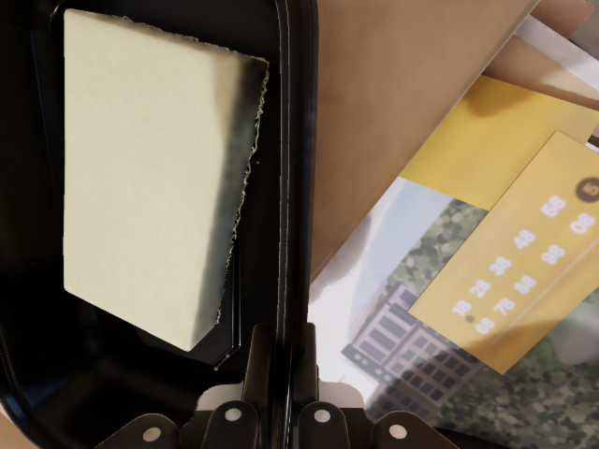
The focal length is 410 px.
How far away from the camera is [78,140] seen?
148mm

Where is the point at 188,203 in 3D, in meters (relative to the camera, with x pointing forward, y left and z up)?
(0.140, 0.038, 0.007)

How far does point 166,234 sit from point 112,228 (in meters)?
0.025

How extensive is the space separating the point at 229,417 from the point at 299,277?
0.038 meters

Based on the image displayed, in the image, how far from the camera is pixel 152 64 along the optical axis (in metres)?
0.127

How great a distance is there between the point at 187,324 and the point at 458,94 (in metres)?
0.127

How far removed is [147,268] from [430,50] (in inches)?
4.98

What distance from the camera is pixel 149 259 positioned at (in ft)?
0.507

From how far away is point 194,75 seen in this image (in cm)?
12.3

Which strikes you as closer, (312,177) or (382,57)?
(312,177)

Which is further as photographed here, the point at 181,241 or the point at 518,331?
the point at 518,331

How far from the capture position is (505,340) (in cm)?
18.4

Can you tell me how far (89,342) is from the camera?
21.8cm

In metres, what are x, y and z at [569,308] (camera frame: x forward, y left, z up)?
(0.170, -0.113, -0.035)

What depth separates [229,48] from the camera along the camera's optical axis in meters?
0.143

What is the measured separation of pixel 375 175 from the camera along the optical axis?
5.89 inches

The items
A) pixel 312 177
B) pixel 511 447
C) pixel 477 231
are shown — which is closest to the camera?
pixel 312 177
